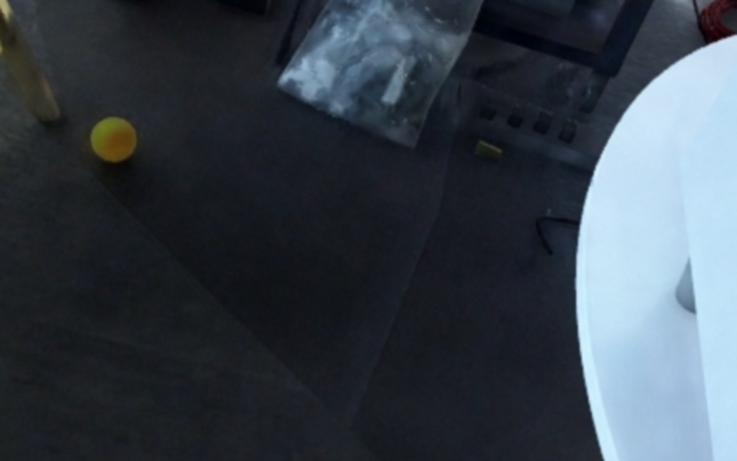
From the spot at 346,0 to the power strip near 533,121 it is 0.4 m.
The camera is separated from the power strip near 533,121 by 2.0 m.
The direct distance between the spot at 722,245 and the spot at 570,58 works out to 1.5 m.
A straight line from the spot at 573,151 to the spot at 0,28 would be 1.0 m long.
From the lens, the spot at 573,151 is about 1.9 m away.
